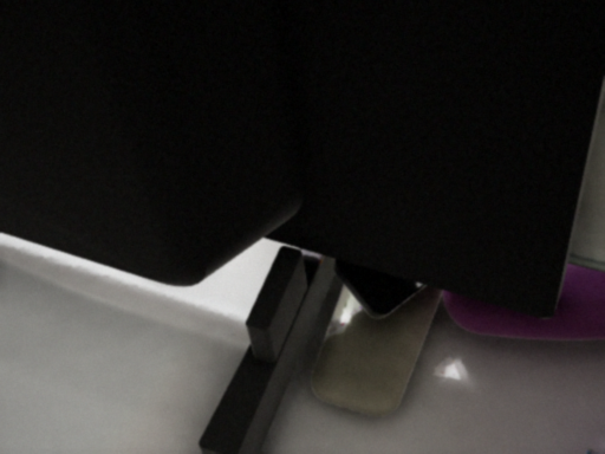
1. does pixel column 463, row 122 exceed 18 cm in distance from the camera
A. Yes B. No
A.
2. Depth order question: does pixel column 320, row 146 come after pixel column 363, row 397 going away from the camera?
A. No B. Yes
A.
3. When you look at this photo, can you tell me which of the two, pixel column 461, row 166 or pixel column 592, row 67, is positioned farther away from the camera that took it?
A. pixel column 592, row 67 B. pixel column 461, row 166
B.
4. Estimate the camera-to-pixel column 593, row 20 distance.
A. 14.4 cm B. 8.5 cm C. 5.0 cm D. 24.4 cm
D.
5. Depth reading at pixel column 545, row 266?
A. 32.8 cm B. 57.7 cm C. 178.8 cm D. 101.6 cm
A.
